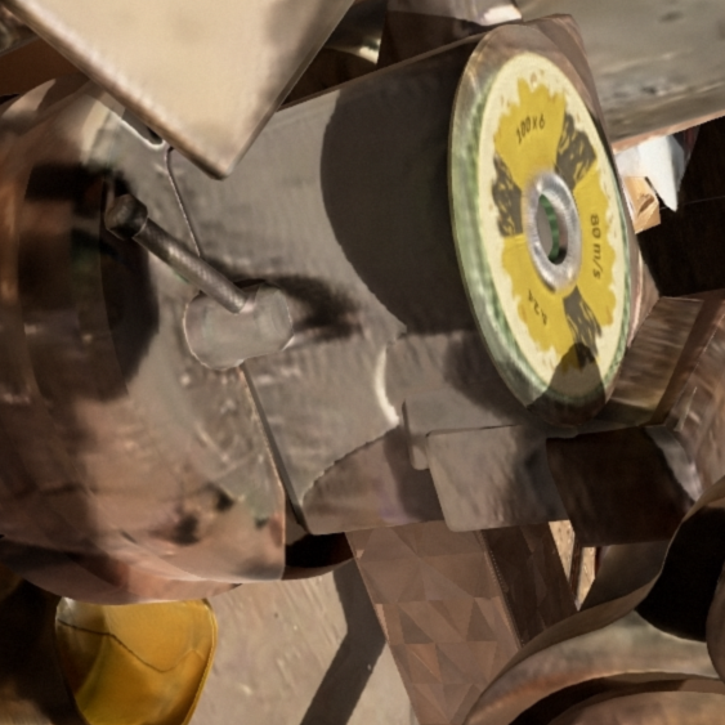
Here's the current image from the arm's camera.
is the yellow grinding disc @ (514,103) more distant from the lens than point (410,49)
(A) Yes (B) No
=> B
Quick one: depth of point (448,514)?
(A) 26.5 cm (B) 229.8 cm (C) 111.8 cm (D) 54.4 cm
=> A
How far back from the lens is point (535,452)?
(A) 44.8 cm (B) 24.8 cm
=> B
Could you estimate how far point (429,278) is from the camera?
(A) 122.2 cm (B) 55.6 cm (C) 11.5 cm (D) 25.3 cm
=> D
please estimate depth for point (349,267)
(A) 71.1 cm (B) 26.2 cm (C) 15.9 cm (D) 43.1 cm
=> B
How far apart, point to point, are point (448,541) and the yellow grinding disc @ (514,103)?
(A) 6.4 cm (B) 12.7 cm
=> B
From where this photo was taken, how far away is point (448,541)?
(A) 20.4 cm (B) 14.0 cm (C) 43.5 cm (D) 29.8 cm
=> D
